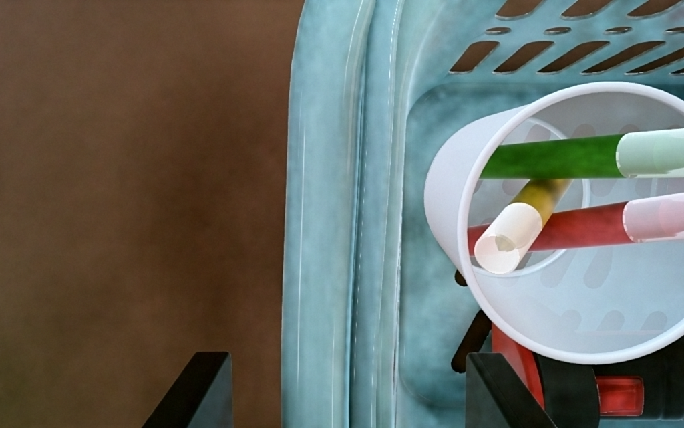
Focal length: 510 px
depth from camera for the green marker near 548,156 Approx. 18.8 centimeters
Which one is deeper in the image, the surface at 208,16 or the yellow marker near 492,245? The surface at 208,16
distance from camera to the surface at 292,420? Approx. 8.5 centimeters
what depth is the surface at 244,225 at Approx. 26.4 centimeters
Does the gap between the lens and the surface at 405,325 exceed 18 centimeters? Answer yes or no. Yes
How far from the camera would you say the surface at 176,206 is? Approx. 26.4 centimeters
